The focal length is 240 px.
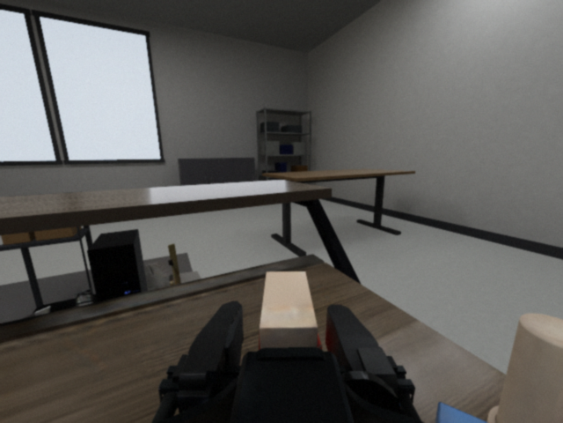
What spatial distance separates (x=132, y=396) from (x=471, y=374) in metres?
0.279

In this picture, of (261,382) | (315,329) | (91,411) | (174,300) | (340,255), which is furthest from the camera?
(340,255)

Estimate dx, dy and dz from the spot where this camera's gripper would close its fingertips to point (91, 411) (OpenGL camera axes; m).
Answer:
(-0.142, -0.084, -0.035)

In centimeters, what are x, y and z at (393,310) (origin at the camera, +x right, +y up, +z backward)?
(13.5, -11.9, -28.7)

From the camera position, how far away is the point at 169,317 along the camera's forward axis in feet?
0.920

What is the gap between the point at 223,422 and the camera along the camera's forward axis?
7.5cm

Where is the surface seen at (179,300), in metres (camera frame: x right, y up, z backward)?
(-0.134, -0.117, -0.315)

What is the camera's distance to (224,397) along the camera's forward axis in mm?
73

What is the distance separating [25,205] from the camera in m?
0.272

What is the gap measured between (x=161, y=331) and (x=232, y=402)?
0.750 feet

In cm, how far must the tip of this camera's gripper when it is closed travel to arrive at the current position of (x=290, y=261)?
28.5

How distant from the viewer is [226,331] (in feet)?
0.364

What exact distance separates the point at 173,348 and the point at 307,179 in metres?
1.854

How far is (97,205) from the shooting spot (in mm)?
265

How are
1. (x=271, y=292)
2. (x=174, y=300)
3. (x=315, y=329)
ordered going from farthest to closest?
(x=174, y=300) → (x=271, y=292) → (x=315, y=329)

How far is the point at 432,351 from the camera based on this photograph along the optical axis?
0.227m

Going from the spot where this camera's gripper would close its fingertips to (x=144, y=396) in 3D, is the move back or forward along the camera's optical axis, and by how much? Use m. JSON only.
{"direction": "forward", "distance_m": 0.046}

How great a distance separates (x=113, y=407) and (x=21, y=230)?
178 millimetres

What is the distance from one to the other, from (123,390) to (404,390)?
0.704ft

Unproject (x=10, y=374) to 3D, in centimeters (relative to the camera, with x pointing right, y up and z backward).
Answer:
(-23.7, -14.2, -20.9)

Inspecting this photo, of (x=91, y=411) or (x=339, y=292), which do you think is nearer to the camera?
(x=91, y=411)

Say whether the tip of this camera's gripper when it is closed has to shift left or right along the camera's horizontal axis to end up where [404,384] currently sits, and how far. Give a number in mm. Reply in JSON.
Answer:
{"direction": "right", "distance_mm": 47}

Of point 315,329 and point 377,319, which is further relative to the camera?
point 377,319

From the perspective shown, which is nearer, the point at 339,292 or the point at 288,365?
the point at 288,365

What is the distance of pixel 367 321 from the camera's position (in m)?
0.269

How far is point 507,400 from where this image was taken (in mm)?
141

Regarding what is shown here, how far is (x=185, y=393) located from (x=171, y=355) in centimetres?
16.9
